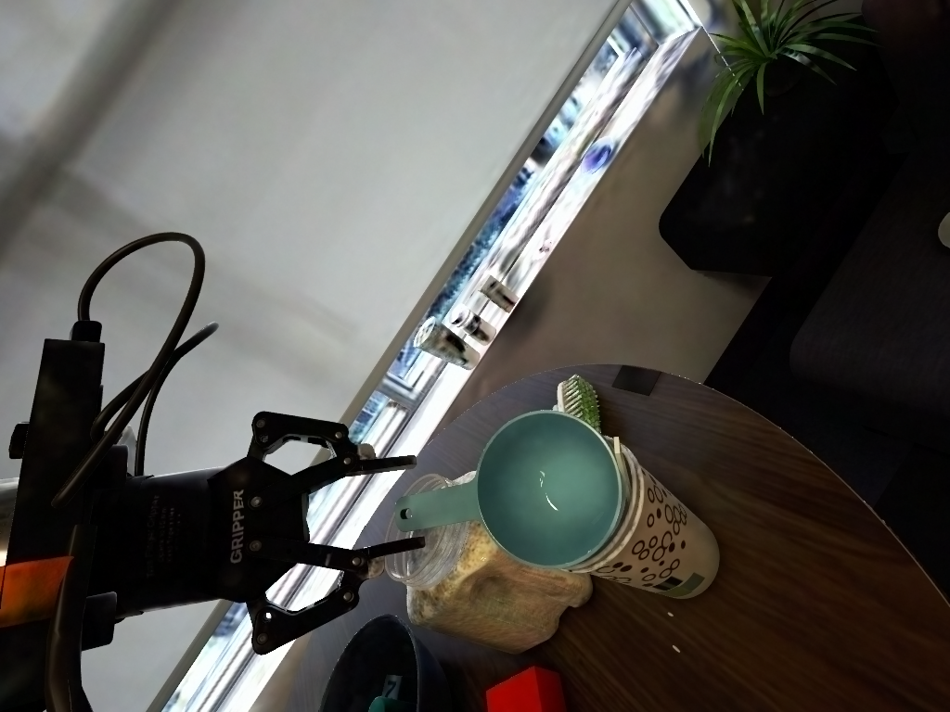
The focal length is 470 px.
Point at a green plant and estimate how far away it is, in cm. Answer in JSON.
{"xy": [771, 69], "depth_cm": 115.4}
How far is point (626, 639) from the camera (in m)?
0.35
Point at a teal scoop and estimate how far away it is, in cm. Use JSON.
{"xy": [525, 471], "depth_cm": 33.0}
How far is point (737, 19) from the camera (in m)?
1.24
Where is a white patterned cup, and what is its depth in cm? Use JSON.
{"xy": [671, 565], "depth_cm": 29.5}
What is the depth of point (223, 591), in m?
0.26
